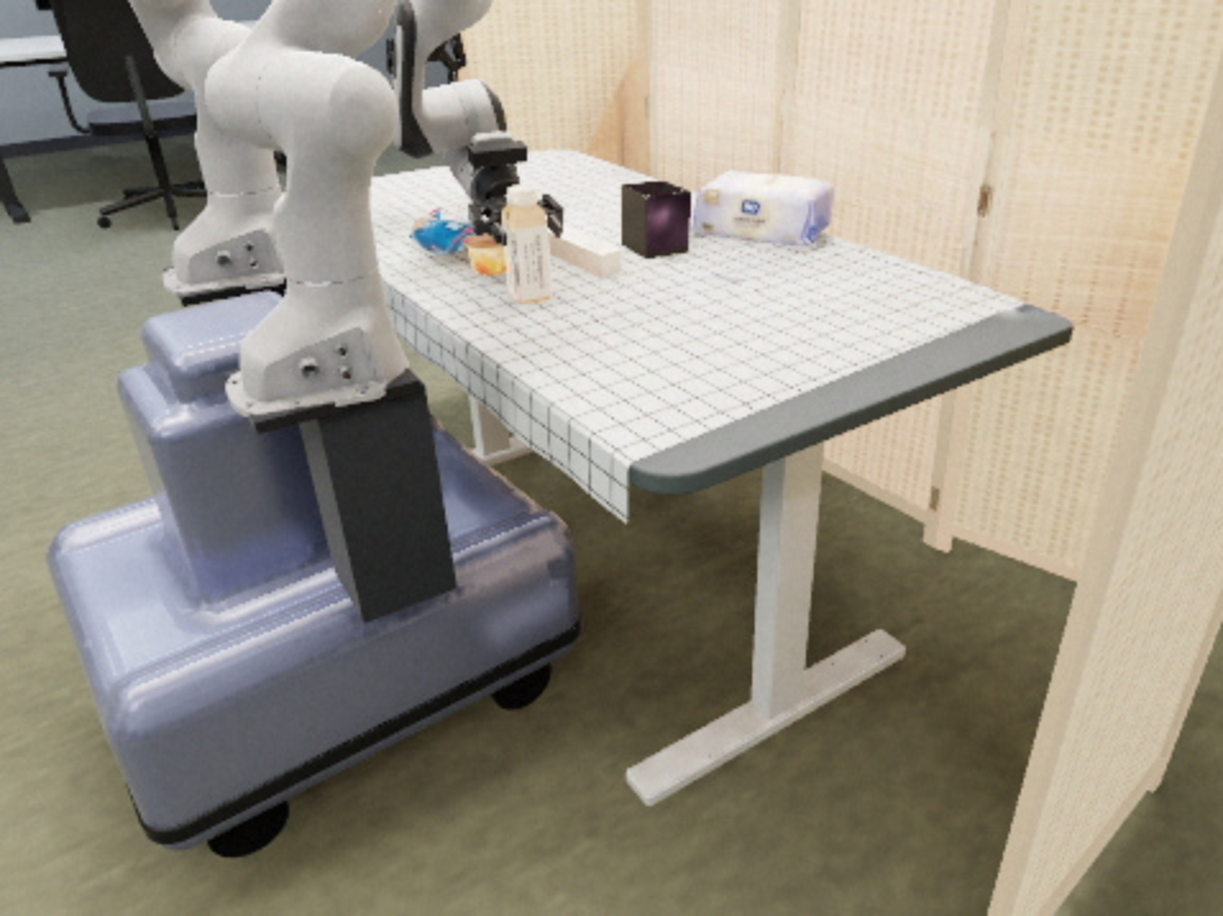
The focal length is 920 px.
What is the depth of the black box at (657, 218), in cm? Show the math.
True size ≈ 12.5 cm
Opposite edges: (621, 218), (690, 218)
Size in pixels = 690 - 621 = 69 px
Distance from the camera = focal length * true size / size in pixels = 920 * 12.5 / 69 = 166.7 cm
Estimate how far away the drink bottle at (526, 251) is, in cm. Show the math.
True size ≈ 14.5 cm
Opposite edges: (523, 205), (531, 301)
Size in pixels = sqrt((531 - 523)^2 + (301 - 205)^2) = 96 px
Distance from the camera = focal length * true size / size in pixels = 920 * 14.5 / 96 = 139.0 cm
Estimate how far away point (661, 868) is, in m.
1.389
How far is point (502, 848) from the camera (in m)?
1.424
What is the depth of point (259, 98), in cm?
99.3
